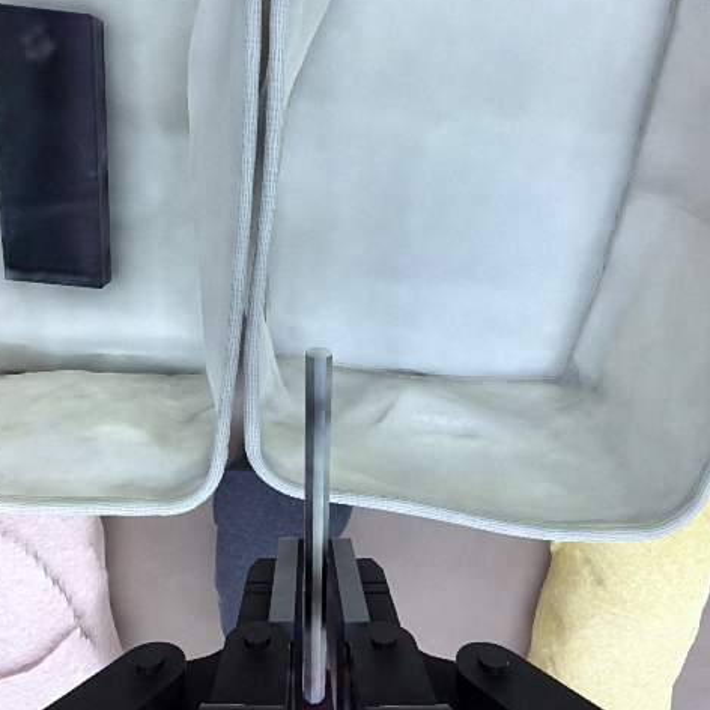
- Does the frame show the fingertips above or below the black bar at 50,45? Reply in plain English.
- In the frame, the fingertips are below the black bar at 50,45.
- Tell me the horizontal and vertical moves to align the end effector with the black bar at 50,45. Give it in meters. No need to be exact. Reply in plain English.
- Lining the jaws up with the black bar at 50,45 requires a translation of 0.14 m left and 0.20 m up.
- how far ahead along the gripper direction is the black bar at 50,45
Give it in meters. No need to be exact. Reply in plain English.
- Measured along the approach axis, the fingertips are short of the black bar at 50,45 by 0.17 m.
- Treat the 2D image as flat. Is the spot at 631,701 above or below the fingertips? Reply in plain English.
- In the 2D image, the spot at 631,701 is below the fingertips.
